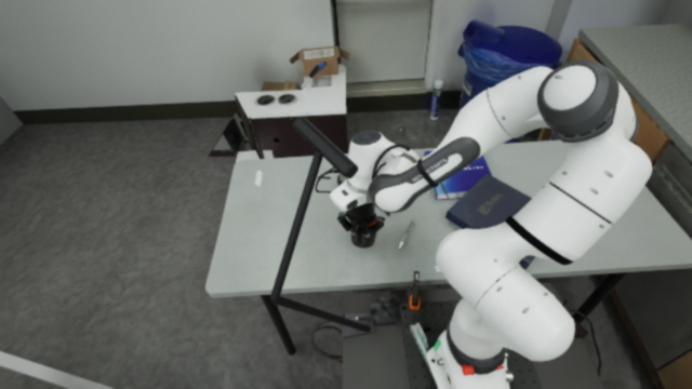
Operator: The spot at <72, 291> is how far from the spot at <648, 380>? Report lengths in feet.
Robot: Best guess: 9.1 feet.
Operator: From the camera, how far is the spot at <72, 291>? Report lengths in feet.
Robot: Approximately 6.6 feet.
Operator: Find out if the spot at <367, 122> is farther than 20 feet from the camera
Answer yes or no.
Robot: No.
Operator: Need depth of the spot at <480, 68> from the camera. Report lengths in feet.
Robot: About 7.1 feet.
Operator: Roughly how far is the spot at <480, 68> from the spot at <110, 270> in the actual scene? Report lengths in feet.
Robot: I get 7.9 feet.
